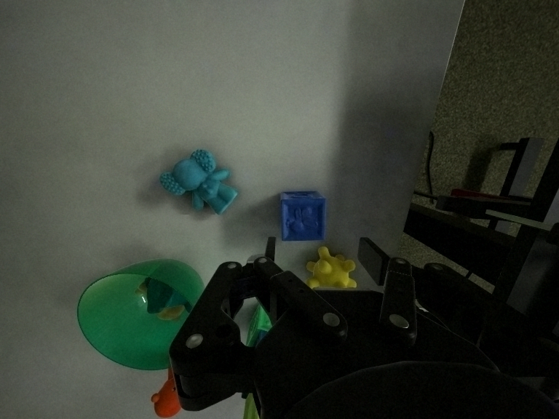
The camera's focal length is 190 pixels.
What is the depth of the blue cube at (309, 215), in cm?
23.3
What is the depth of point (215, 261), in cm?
30.2
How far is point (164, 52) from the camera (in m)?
0.226
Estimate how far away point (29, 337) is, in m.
0.344
